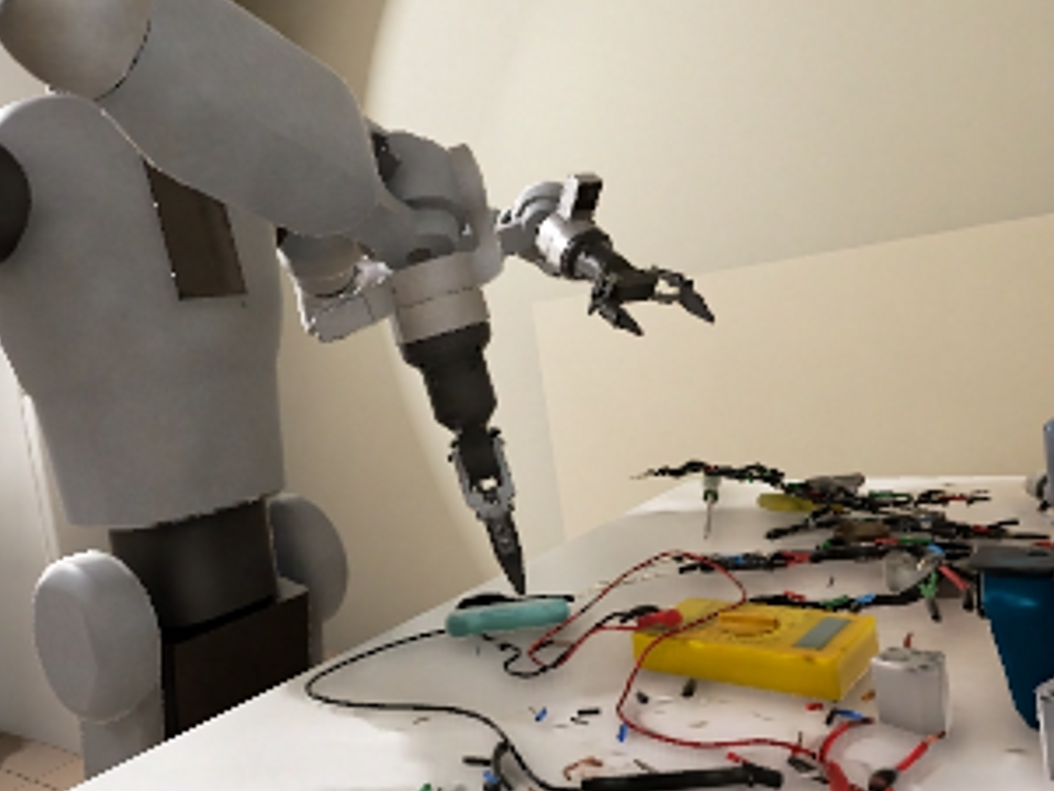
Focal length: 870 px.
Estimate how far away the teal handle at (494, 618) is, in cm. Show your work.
True size ~ 9.4 cm
Endpoints: (445, 624), (570, 609)
Size in the image = sqrt((570 - 445)**2 + (624 - 609)**2) = 126 px
Distance = focal length * true size / size in the image = 870 * 9.4 / 126 = 64.9 cm
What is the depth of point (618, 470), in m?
2.422
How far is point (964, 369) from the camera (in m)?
1.856
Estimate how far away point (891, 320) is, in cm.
193.2
